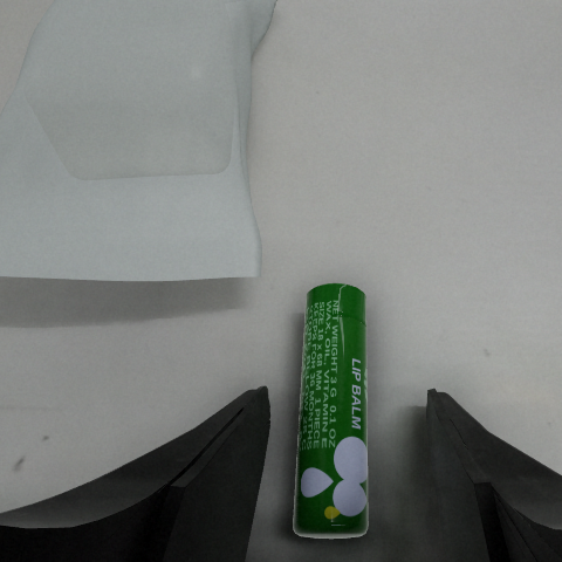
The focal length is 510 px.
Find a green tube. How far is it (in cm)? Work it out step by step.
Position in the image: (328, 300)
Edges: (305, 305), (366, 305)
Size in pixels = 366 - 305 = 61 px
True size ≈ 1.9 cm
Depth = focal length × true size / size in pixels = 510 × 1.9 / 61 = 15.9 cm
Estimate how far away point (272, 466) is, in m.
0.149
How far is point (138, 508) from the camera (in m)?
0.075
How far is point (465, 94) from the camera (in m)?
0.226
